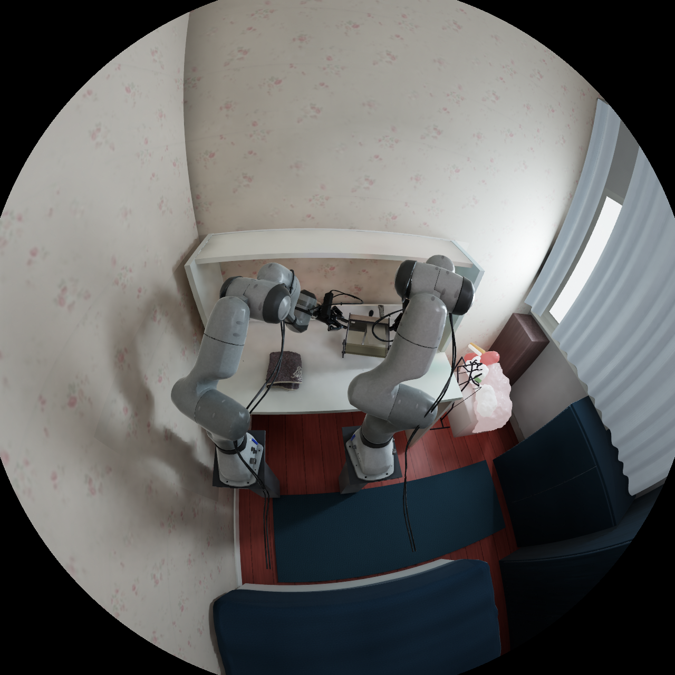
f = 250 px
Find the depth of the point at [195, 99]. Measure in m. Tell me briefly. It's 0.511 metres away.
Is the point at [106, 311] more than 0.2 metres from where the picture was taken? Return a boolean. True
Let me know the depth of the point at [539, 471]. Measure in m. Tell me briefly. 1.031 metres or so.
